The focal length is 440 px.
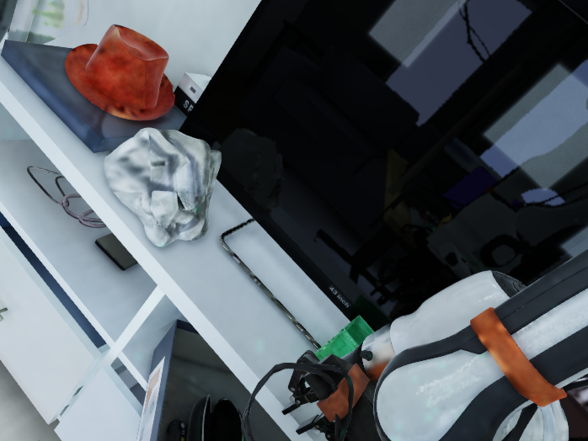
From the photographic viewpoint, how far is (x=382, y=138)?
76.7cm

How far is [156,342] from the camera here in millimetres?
820

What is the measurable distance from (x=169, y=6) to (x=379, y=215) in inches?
30.53

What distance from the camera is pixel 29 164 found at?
0.94 metres

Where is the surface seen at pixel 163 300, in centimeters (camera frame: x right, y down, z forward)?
(-21.9, 13.4, 69.9)

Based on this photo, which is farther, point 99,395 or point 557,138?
point 99,395

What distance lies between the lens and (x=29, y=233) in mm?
810

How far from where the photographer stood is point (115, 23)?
1.19 metres

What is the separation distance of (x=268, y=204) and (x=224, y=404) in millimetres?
388

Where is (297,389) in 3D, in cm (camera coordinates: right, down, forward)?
(0.3, 23.1, 58.0)

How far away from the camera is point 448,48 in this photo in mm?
710

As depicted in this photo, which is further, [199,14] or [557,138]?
[199,14]

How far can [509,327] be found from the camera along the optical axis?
31.6 cm

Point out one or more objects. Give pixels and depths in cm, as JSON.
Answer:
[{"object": "crumpled cloth", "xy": [182, 163], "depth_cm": 71.3}, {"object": "red hat", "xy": [129, 81], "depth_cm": 85.4}]

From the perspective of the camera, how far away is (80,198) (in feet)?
3.18

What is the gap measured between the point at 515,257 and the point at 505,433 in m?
0.45

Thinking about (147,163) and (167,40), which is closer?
(147,163)

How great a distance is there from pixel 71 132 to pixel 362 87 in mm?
518
